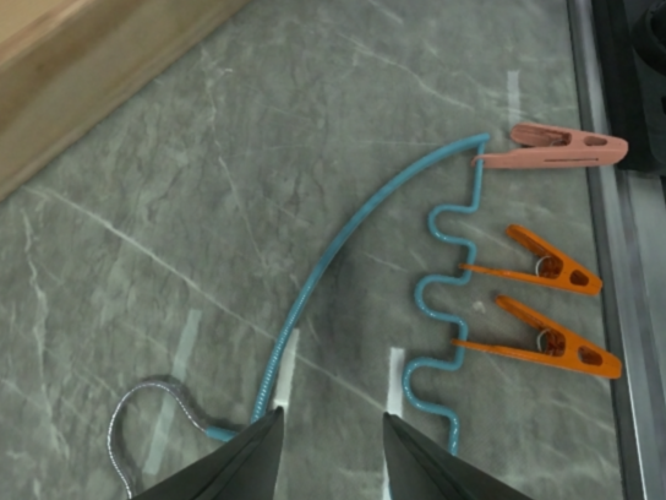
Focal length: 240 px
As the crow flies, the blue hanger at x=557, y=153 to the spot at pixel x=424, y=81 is 10.9 centimeters.
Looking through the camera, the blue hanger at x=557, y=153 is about 14.1 centimeters away.
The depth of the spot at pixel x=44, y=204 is 17.1 centimeters.
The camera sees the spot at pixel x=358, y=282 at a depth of 15.5 centimeters.
